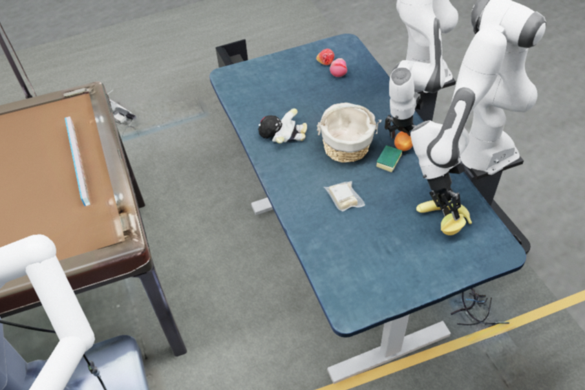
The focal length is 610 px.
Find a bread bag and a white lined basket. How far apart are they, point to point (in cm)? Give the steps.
Bread bag: at (344, 196), depth ≈ 219.3 cm
White lined basket: at (349, 133), depth ≈ 241.7 cm
Offset across the image ≈ 25.3 cm
Depth offset = 241.7 − 219.3 = 22.4 cm
Distance = √(offset across the image² + depth offset²) = √(25.3² + 22.4²) = 33.8 cm
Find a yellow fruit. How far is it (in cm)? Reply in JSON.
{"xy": [449, 222], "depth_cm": 206.9}
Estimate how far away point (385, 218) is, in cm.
218.4
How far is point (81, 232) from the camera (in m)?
2.164
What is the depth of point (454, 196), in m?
2.005
